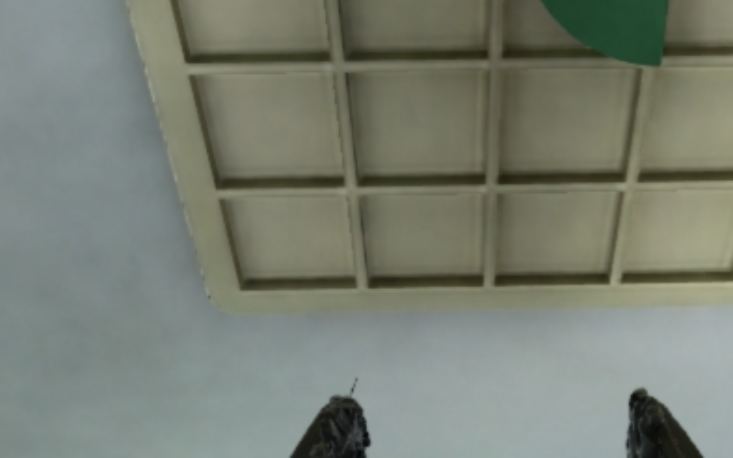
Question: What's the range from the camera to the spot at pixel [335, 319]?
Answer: 20.1 cm

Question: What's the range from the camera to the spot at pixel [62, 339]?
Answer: 21.4 cm

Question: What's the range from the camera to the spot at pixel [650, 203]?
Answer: 16.6 cm

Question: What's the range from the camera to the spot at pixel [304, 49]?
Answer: 15.0 cm

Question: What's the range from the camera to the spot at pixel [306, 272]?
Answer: 18.8 cm

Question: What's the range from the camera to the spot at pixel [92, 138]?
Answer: 17.2 cm

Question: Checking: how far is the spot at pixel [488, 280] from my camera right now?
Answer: 18.0 cm

